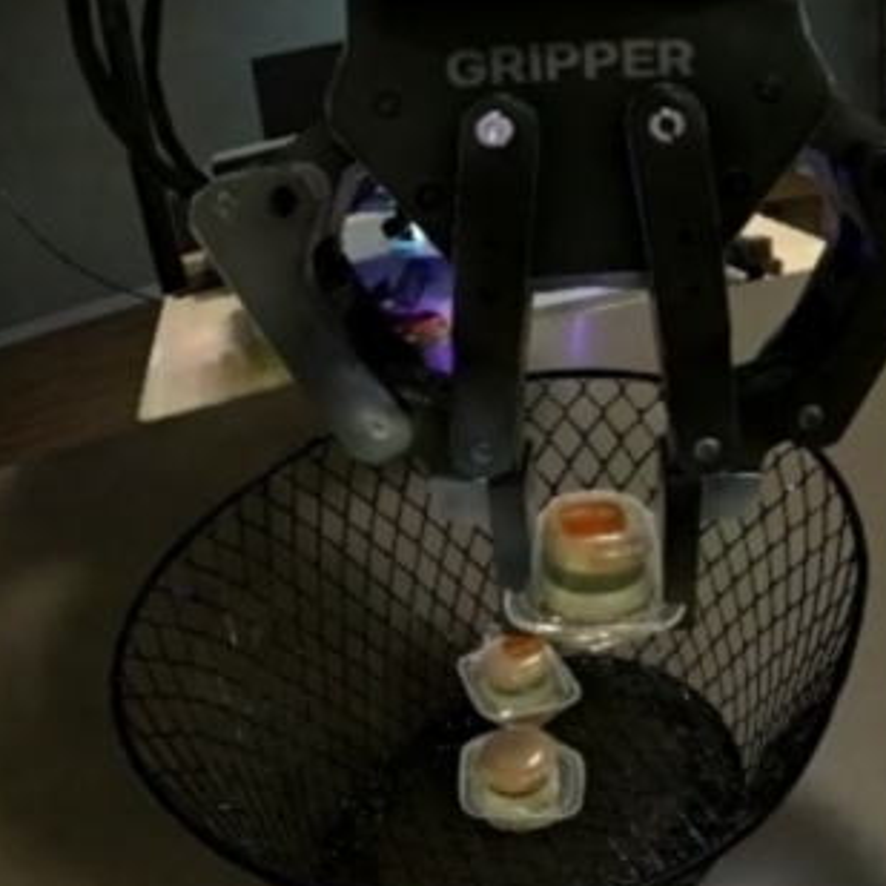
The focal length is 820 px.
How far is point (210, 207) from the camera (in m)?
0.127
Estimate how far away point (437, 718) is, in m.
0.289
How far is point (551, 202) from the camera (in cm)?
12.6
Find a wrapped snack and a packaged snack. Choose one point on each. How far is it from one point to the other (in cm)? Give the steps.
Wrapped snack: at (617, 577), depth ≈ 15.8 cm
Packaged snack: at (523, 787), depth ≈ 22.9 cm
Gap across the image ≈ 7.2 cm
Depth gap = 22.9 − 15.8 = 7.1 cm
Distance = √(gap across the image² + depth gap²) = √(7.2² + 7.1²) = 10.1 cm
